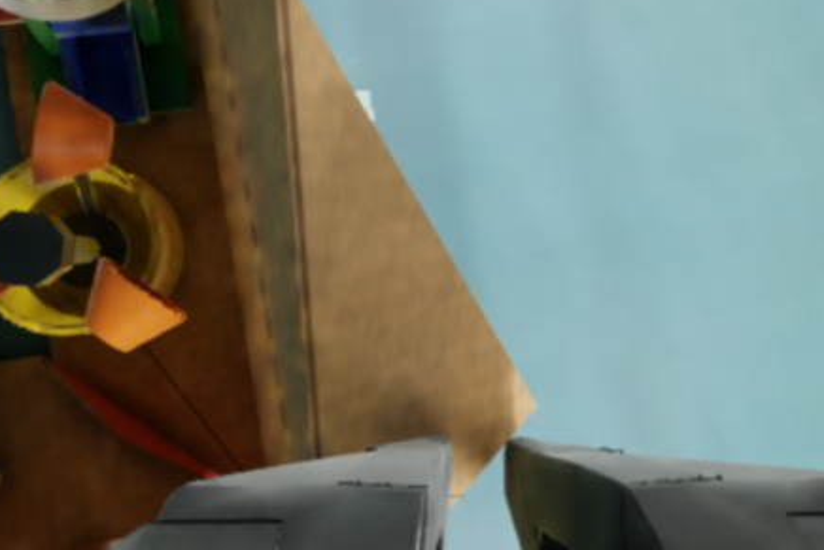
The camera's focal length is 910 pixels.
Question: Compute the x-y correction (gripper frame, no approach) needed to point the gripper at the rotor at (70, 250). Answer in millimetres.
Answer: 81 to the left, 30 up

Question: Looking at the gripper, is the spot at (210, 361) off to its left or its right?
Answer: left

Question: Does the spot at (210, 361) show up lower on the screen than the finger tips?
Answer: no

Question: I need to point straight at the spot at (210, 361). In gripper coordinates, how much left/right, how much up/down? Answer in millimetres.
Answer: 80 to the left, 30 down

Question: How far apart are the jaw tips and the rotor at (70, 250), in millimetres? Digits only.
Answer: 92

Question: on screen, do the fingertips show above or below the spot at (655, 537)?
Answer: above

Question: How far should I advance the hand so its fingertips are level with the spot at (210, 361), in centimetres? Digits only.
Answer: 12.8

